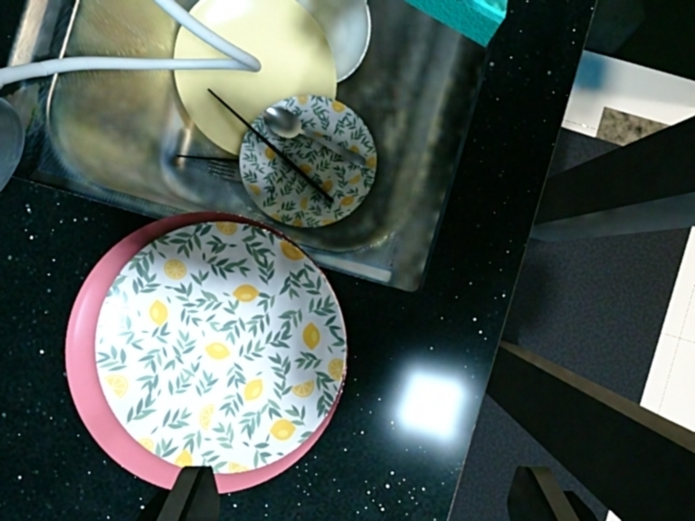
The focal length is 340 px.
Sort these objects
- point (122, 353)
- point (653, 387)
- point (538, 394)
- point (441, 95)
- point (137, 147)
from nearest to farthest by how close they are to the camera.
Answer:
point (122, 353)
point (441, 95)
point (137, 147)
point (538, 394)
point (653, 387)

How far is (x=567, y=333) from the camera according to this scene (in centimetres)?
113.0

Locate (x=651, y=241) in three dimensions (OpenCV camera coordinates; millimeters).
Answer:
(1021, -62, 1131)

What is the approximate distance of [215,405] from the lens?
28.0cm

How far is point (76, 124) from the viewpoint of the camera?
0.359 meters

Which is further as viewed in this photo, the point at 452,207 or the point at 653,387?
the point at 653,387

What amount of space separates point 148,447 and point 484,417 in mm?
1128

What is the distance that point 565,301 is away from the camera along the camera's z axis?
1131 millimetres

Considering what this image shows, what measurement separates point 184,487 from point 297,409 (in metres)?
0.198

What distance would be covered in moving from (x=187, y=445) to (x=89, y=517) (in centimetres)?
12.0

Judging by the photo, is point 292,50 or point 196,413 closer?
point 196,413

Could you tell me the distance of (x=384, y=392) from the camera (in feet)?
0.949

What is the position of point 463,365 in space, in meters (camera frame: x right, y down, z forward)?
(0.100, 0.091, 0.289)

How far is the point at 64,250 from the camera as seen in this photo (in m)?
0.292

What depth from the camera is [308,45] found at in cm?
49.2

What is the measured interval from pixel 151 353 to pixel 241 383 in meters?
0.079

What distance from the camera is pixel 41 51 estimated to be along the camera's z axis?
32.6 centimetres
